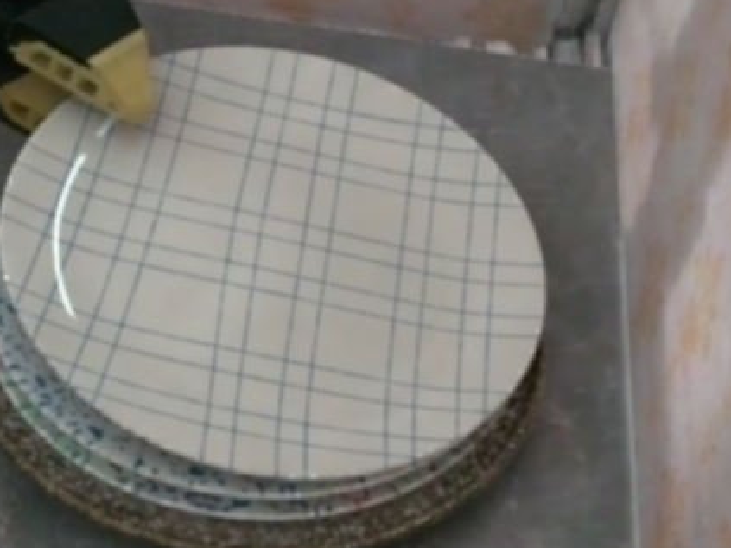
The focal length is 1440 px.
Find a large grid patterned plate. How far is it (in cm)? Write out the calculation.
Location: (317, 303)
Edge pixels: (10, 176), (533, 350)
Apparent size = √((533 − 10)² + (350 − 176)²) = 551 px
True size ≈ 25.1 cm
Depth = focal length × true size ÷ apparent size = 1440 × 25.1 ÷ 551 = 65.6 cm
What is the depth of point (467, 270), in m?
0.691
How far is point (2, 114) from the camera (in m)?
0.697
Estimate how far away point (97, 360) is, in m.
0.614
